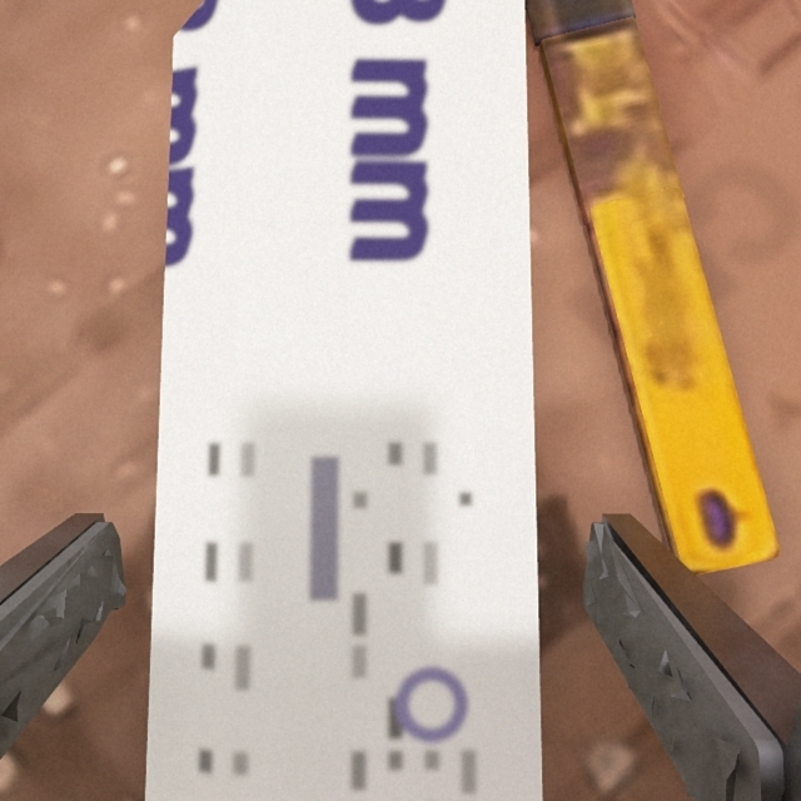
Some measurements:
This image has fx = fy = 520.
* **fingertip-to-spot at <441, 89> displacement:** right by 14 mm, up by 71 mm and forward by 17 mm
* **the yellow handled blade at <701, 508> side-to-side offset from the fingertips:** right by 69 mm
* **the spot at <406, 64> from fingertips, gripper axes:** right by 8 mm, up by 75 mm and forward by 18 mm
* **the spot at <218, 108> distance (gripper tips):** 73 mm
